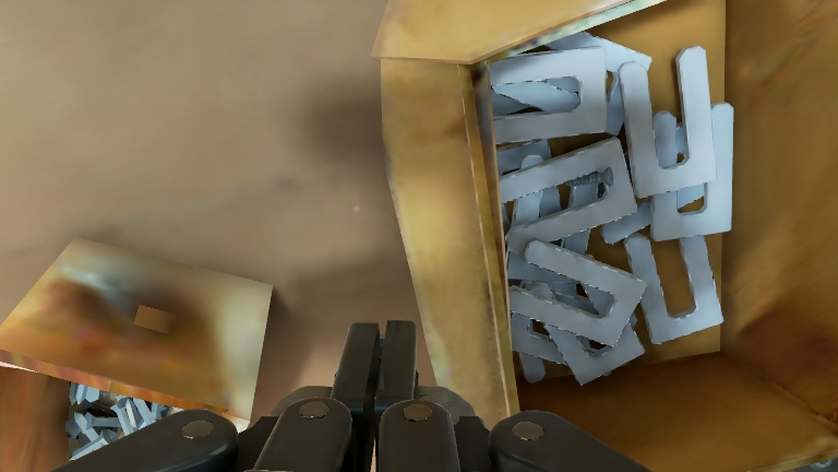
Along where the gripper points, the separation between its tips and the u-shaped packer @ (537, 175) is 11 cm.
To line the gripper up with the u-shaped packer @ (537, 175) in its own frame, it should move 5 cm right and 2 cm up.
